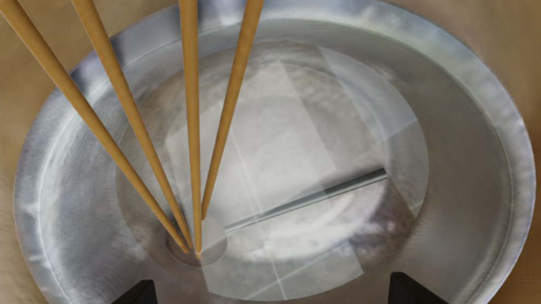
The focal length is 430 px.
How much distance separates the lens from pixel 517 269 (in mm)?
289

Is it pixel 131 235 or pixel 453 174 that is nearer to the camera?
pixel 453 174

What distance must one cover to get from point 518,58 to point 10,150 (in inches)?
12.84

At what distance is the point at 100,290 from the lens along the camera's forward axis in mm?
262

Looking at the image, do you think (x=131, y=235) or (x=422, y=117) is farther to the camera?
(x=131, y=235)

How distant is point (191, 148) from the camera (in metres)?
0.214

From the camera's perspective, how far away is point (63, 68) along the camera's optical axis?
16.3cm

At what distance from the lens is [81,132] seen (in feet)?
0.686

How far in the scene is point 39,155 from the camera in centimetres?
19.4

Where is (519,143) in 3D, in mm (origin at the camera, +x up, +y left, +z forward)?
(4, -118, 206)

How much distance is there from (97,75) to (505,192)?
0.205 meters

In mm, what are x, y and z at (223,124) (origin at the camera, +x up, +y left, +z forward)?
(13, 23, 209)

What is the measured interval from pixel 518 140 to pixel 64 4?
0.801ft

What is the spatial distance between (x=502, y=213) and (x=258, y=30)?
161 mm

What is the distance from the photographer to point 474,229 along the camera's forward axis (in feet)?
0.836

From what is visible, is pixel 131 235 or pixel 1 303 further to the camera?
pixel 131 235

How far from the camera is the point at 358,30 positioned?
0.184 metres
